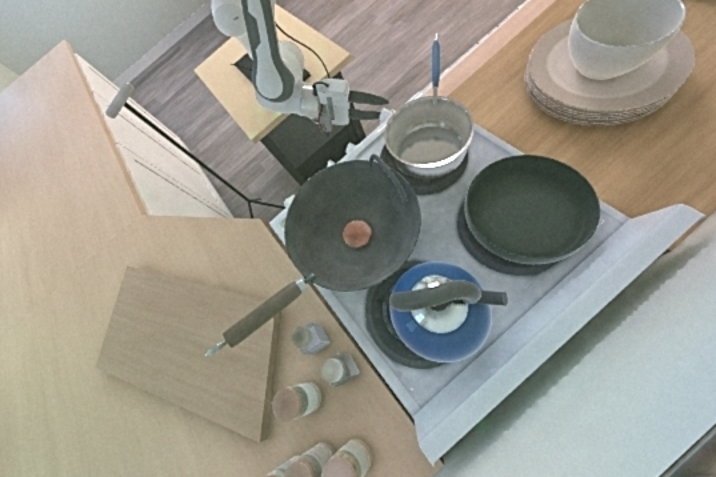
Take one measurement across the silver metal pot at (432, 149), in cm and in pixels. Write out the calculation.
True size ≈ 14.3 cm
Edges: (414, 99), (473, 132)
Apparent size = √((473 - 414)² + (132 - 99)²) = 68 px
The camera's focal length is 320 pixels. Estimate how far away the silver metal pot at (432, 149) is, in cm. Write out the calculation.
Depth = focal length · true size / apparent size = 320 · 14.3 / 68 = 67.3 cm
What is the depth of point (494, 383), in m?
0.429
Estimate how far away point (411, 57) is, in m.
2.043
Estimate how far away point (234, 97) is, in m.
1.279
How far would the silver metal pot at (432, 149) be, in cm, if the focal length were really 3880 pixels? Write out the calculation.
Depth = focal length · true size / apparent size = 3880 · 14.3 / 68 = 815.9 cm
